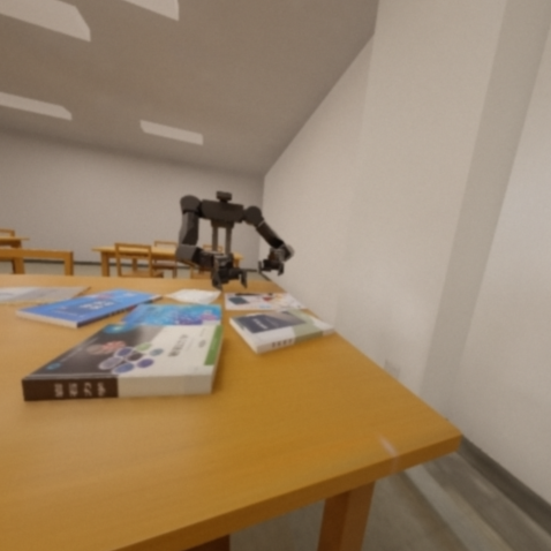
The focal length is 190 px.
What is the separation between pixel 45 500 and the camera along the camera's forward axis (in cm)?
18.3

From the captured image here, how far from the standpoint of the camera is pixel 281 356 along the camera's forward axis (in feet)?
1.465

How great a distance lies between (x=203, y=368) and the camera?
33.0 cm

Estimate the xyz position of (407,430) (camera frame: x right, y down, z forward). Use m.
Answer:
(0.197, 0.235, 0.285)

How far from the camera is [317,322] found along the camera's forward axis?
0.617 meters

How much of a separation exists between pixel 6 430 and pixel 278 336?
0.427 metres

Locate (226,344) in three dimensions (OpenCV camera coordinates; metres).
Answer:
(-0.122, 0.177, 0.481)

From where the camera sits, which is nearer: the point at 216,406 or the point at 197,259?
the point at 216,406

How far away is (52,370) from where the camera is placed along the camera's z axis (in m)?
0.298

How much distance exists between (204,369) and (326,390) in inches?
8.73

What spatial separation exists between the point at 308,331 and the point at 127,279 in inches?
39.49

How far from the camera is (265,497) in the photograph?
19.7 cm

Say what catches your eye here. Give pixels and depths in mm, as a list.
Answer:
- white printed envelope (262, 304): 795 mm
- blue textbook (98, 306): 609 mm
- white packet (199, 297): 802 mm

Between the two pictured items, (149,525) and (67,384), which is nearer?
(149,525)

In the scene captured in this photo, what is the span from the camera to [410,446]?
0.857ft

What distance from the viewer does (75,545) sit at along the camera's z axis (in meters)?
0.159

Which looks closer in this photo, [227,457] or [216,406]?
[227,457]

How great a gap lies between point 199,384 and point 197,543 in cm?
16.2
